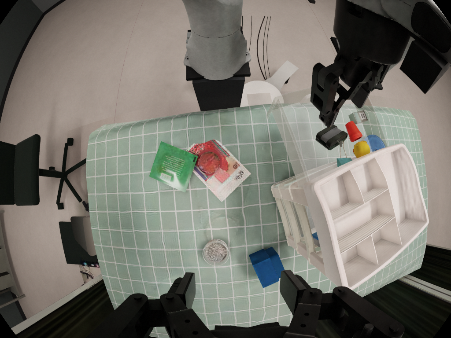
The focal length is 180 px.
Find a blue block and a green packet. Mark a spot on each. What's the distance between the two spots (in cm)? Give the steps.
Blue block: at (269, 272), depth ≈ 33.4 cm
Green packet: at (179, 167), depth ≈ 41.2 cm
Gap across the image ≈ 29.4 cm
Depth gap = 41.2 - 33.4 = 7.8 cm
Distance = √(gap across the image² + depth gap²) = √(29.4² + 7.8²) = 30.4 cm
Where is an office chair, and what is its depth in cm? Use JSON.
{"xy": [20, 157], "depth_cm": 66.4}
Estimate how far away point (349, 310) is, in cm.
6.2
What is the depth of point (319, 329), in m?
0.51
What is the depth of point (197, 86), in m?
0.46
